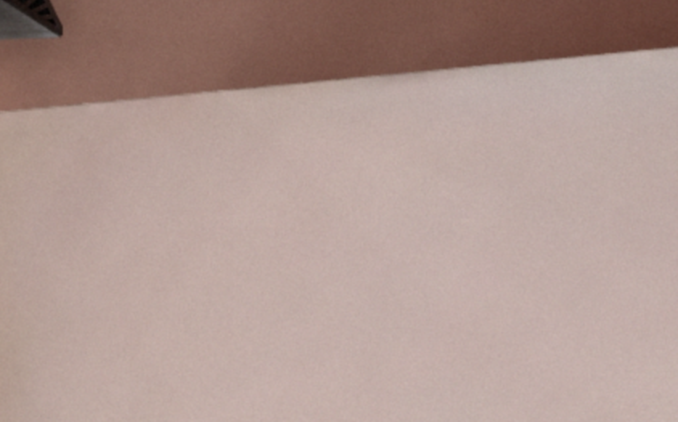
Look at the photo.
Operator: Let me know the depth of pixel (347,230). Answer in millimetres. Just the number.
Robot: 91
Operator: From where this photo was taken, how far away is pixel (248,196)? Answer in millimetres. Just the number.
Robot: 92
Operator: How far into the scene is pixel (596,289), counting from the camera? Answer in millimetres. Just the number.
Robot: 89
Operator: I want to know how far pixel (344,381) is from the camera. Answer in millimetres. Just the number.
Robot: 91
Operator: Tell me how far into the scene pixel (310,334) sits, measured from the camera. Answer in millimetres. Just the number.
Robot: 91
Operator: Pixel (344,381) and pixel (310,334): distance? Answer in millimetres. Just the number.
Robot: 8
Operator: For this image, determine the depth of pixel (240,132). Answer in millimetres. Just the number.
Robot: 93
